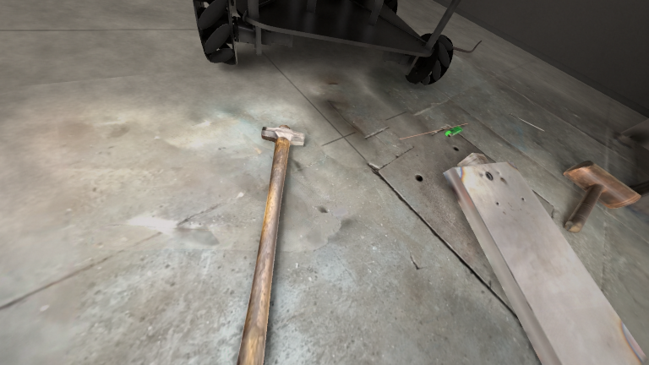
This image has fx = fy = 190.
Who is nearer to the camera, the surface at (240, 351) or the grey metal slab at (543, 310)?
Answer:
The surface at (240, 351)
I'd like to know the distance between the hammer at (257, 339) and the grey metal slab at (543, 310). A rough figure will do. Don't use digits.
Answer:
Seventeen inches
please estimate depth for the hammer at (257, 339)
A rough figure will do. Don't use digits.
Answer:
Nine inches
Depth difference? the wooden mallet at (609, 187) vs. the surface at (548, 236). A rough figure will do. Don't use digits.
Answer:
Seven inches
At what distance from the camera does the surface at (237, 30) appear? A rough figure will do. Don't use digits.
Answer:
Seventeen inches
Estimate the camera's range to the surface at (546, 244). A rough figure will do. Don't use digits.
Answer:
Fourteen inches
